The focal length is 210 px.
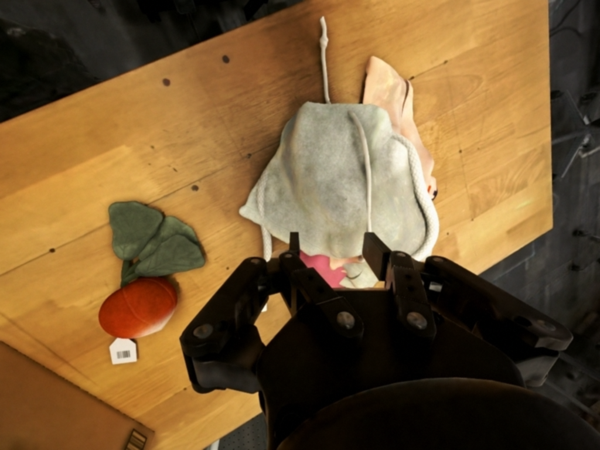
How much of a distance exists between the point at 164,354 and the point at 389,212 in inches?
16.50

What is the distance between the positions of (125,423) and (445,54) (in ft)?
2.657

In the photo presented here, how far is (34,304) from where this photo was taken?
0.925 feet

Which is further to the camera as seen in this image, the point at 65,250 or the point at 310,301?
the point at 65,250

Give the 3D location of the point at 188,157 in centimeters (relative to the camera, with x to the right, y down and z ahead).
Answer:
(-15.3, -9.3, 28.5)

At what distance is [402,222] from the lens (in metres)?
0.274

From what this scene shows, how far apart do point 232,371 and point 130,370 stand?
16.30 inches

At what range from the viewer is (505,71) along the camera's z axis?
14.70 inches

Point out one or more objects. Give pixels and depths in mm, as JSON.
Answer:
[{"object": "vegetable plushie", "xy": [134, 225], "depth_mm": 277}, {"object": "thick white rope", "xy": [416, 176], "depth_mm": 258}, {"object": "white cord", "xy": [369, 229], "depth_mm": 260}]

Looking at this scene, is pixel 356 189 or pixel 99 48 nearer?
pixel 356 189

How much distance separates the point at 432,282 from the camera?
0.121 m

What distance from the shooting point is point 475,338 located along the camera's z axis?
0.242 feet

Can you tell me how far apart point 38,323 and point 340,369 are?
1.477 feet

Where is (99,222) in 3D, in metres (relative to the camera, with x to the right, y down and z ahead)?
(-0.269, -0.003, 0.278)

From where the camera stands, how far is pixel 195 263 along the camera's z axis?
0.298 meters

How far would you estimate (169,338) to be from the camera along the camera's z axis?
340mm

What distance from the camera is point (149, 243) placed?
0.956ft

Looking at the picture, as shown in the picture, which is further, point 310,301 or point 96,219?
point 96,219
